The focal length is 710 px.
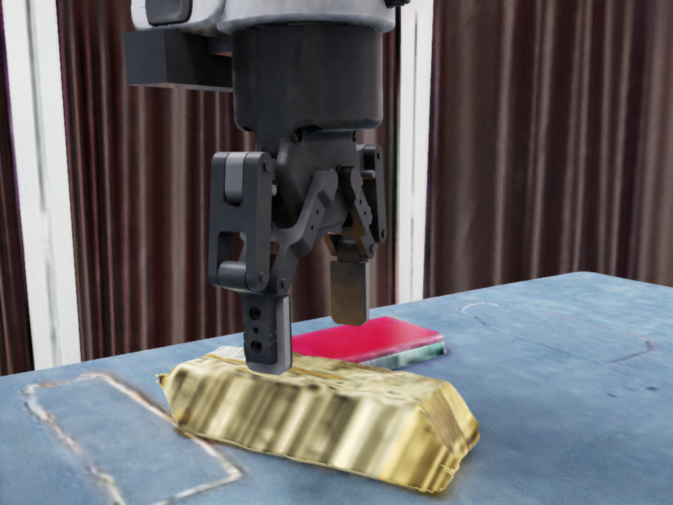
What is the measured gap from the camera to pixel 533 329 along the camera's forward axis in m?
0.603

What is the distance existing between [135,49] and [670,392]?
0.384 metres

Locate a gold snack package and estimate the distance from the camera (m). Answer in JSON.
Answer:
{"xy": [217, 402], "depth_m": 0.386}

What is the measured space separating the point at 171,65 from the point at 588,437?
0.978ft

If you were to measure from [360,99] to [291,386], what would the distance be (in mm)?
148

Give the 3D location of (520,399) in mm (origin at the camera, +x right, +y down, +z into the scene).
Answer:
(117, 93, 451)

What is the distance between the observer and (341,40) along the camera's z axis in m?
0.321

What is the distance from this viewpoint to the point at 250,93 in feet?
1.087

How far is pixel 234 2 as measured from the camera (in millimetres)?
320

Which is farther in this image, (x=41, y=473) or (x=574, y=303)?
(x=574, y=303)

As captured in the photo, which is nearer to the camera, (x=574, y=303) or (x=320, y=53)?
(x=320, y=53)

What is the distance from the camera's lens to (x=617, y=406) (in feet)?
1.435

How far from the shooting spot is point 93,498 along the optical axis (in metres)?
0.337

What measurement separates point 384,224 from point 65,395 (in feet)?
0.785

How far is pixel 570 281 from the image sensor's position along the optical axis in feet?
2.552

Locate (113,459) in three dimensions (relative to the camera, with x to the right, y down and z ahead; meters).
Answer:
(-0.119, 0.110, 0.377)

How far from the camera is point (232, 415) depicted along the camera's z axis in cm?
38.3
